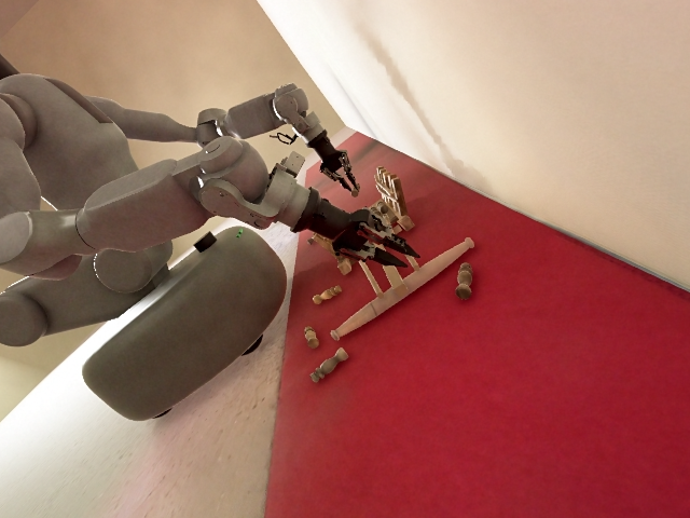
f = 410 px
**Question:** Estimate the distance that separates the turned wooden spindle at (466,273) and the wooden cart at (400,289).
**Answer:** 119 millimeters

**Question:** Camera-to-wooden cart at (400,289) range?
**Answer:** 721 millimeters

**Question:** What's the camera's distance to the turned wooden spindle at (466,273)?
**Answer:** 657 millimeters

**Question:** Please give distance of the spot at (160,262) from the spot at (39,296).
**Answer:** 316 millimeters

**Question:** What's the depth of the spot at (233,132) in this frame?
**Answer:** 1198 millimeters

**Question:** How far away from the viewer does the spot at (271,100) sit?
**Answer:** 1099 millimeters

